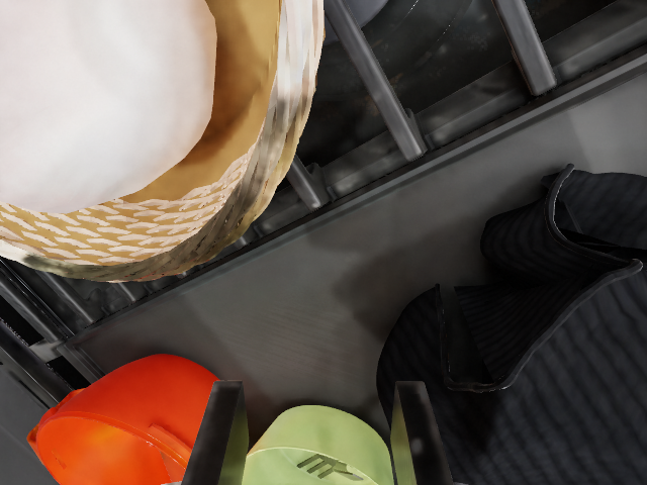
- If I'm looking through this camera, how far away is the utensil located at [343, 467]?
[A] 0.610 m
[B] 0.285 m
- B
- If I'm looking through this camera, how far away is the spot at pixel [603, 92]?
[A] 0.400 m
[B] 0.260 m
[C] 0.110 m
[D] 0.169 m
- D
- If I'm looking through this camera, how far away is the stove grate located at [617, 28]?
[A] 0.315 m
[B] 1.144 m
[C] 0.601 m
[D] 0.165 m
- D
